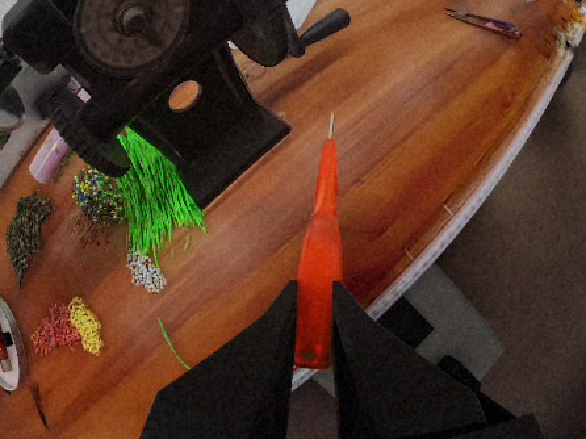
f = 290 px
Query: Approach-axis distance from fingertips to the black hand winder at (111, 33), please.
[a] 0.035 meters [b] 0.018 meters
Result: b
Query: The black hand winder at (111, 33) on the left side of the tool?
[a] Yes [b] No
Result: a
